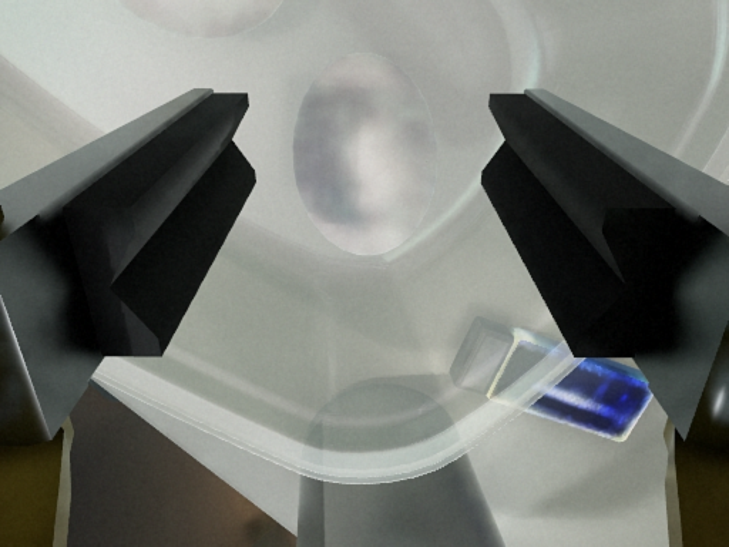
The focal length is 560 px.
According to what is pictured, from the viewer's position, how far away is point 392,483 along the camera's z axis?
15.6 cm

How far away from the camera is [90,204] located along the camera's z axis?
62 millimetres

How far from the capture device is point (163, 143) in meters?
0.084

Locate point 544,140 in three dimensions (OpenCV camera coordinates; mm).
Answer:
(28, -20, 86)

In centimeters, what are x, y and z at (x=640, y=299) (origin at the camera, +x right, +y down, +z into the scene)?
(3.3, 0.3, 6.6)

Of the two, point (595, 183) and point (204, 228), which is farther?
point (204, 228)

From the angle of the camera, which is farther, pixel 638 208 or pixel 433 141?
pixel 433 141

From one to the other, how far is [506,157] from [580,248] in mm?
46

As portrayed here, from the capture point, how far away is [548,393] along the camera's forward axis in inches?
8.16

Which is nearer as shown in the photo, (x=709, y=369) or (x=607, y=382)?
(x=709, y=369)

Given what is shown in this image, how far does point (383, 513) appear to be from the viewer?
0.146 meters

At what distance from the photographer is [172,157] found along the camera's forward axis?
0.078 m

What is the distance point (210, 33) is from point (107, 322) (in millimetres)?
102

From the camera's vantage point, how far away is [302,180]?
6.09 inches

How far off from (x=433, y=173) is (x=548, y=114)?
0.057m

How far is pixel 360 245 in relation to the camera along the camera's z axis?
0.525 ft

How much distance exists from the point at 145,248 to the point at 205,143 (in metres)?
0.022
